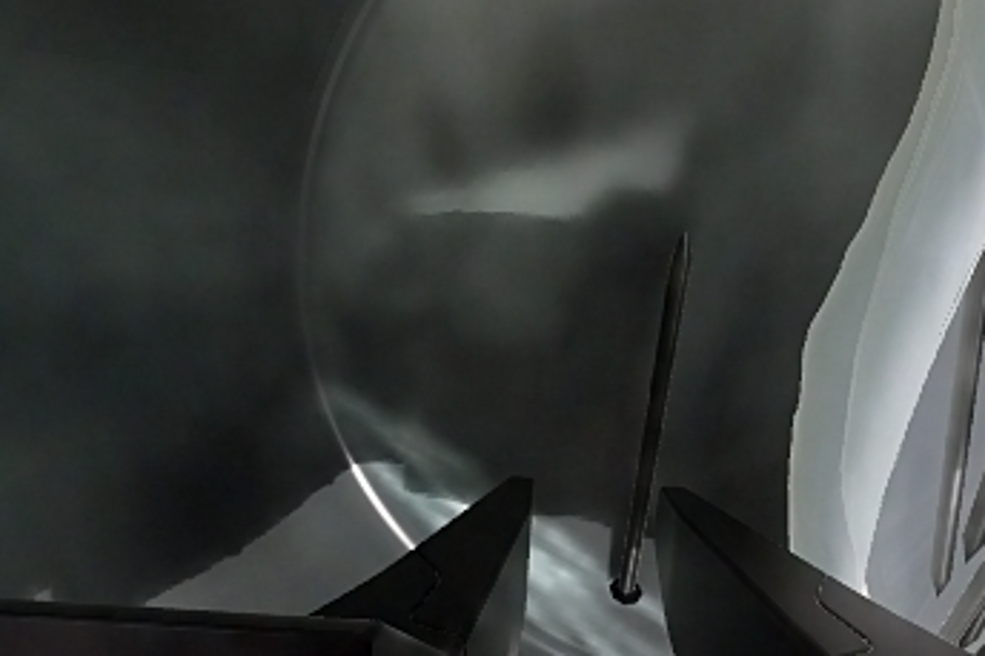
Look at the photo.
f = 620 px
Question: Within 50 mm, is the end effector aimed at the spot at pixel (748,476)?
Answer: yes

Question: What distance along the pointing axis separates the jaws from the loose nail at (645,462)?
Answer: Along the gripper's pointing direction, the loose nail at (645,462) lies ahead of the fingertips by 7 mm.

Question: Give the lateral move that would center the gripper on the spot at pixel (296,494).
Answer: The left/right displacement of the spot at pixel (296,494) relative to the tool tip is 56 mm left.

